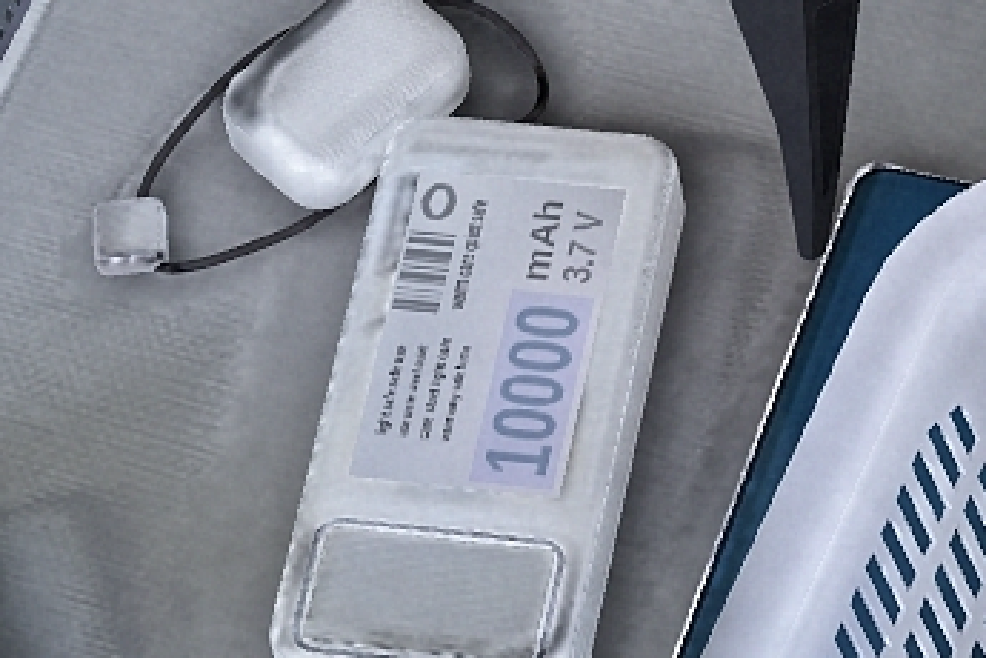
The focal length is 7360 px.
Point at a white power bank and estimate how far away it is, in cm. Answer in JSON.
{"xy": [513, 470], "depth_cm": 167.9}
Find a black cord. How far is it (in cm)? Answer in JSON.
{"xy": [138, 236], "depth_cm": 174.4}
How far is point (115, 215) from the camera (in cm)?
174.8
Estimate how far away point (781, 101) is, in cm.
166.5
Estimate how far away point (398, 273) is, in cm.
171.2
